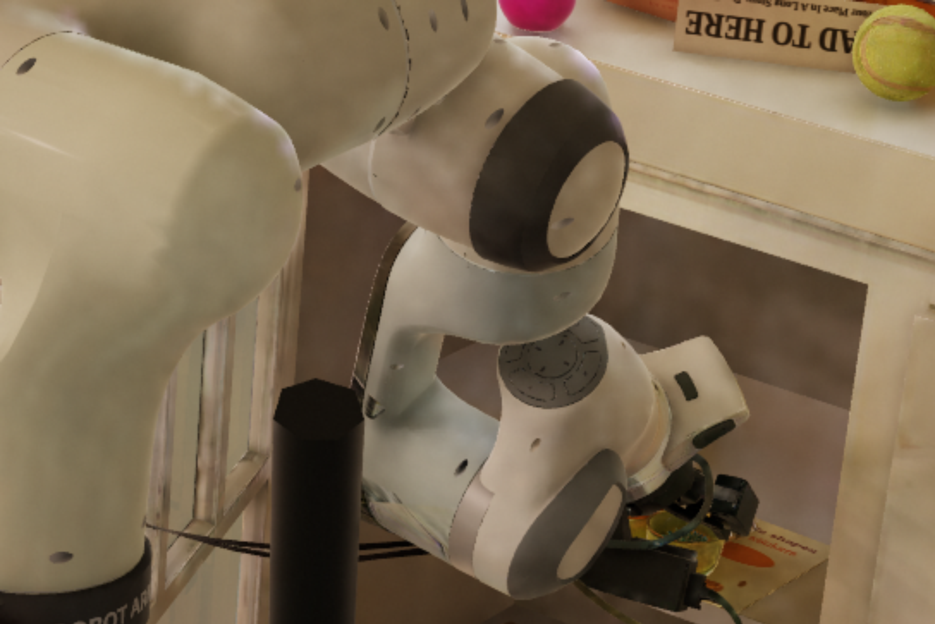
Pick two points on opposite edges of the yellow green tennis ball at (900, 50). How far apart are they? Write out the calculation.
Actual size ≈ 6.2 cm
Opposite edges: (900, 5), (900, 101)
Apparent size = 101 - 5 = 96 px
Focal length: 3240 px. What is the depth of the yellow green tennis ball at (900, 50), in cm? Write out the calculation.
Distance = focal length · actual size / apparent size = 3240 · 6.2 / 96 = 209.2 cm
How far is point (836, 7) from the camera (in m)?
2.182
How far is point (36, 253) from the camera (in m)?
1.391
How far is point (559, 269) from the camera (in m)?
1.835
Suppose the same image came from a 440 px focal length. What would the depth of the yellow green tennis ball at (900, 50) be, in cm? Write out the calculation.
Distance = focal length · actual size / apparent size = 440 · 6.2 / 96 = 28.4 cm
